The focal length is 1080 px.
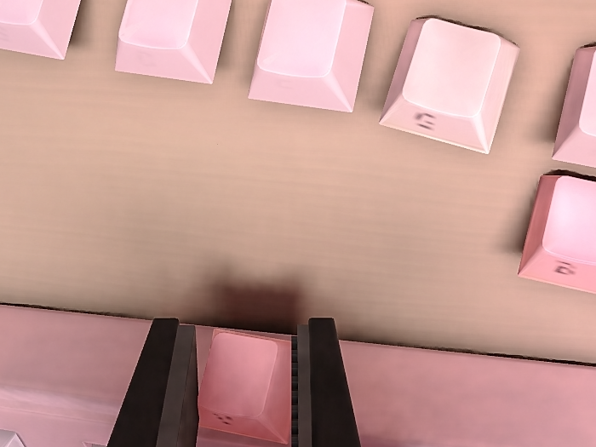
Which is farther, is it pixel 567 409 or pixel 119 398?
pixel 119 398

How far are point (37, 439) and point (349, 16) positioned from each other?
127mm

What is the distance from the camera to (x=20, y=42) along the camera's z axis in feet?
0.621

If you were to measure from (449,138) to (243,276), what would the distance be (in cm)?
7.3

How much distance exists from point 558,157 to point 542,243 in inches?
0.67

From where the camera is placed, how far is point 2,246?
0.252 m

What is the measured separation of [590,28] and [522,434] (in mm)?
76

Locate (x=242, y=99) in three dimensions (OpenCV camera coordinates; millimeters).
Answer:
(-10, -23, 201)

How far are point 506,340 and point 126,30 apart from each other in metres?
0.098

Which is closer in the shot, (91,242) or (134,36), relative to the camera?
(134,36)

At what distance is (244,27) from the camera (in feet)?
0.625

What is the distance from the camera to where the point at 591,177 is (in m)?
0.187

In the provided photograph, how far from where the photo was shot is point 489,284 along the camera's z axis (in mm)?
211

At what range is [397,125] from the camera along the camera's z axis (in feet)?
0.575

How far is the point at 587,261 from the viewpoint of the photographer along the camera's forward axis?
177mm

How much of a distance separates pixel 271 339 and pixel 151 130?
5.0 centimetres

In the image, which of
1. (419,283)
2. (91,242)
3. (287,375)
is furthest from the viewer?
(91,242)

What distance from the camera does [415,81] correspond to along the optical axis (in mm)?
170

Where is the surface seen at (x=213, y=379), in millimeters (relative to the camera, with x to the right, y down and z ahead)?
(-15, 28, 193)

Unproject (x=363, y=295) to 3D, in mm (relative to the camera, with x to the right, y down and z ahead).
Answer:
(14, 15, 224)

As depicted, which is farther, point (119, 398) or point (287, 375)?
point (119, 398)

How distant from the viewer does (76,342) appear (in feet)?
0.803

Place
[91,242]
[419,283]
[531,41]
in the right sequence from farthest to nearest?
[91,242], [419,283], [531,41]
